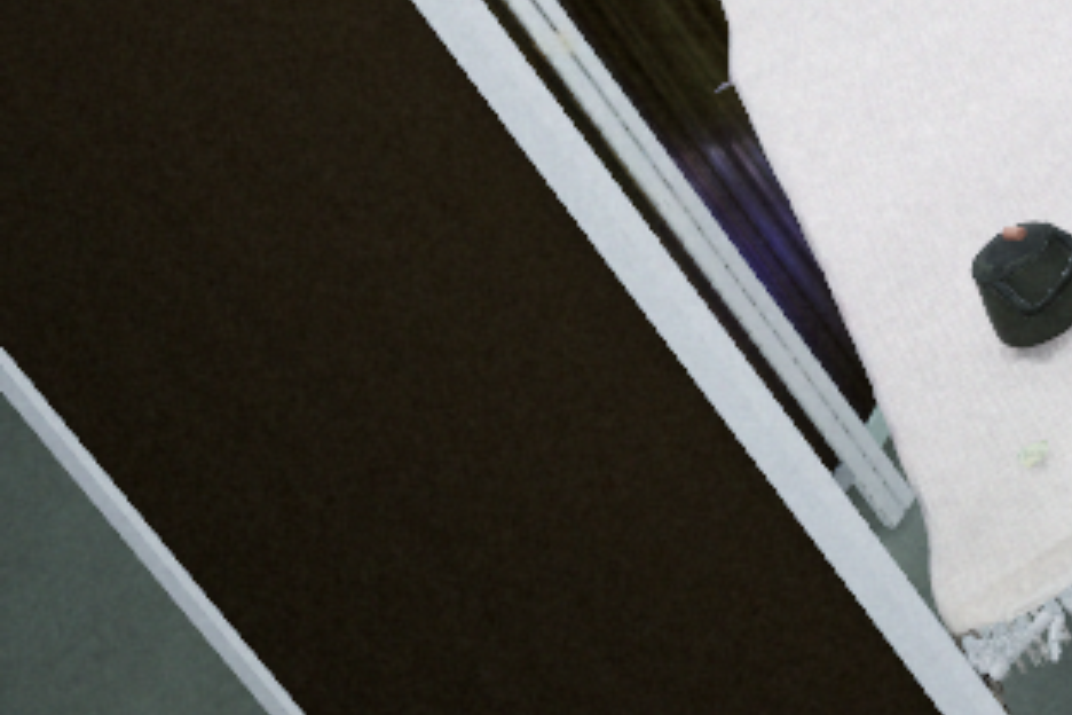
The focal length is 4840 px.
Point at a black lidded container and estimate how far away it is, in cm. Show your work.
Position in the image: (1025, 300)
Edges: (1021, 268), (1070, 329)
Apparent span = √((1070 − 1021)² + (329 − 268)²) = 78 px
Actual span ≈ 6.4 cm
Distance from the camera = focal length × actual span ÷ apparent span = 4840 × 6.4 ÷ 78 = 397.1 cm
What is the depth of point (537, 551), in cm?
334.9
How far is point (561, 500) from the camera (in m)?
3.302
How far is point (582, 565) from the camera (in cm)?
334.0
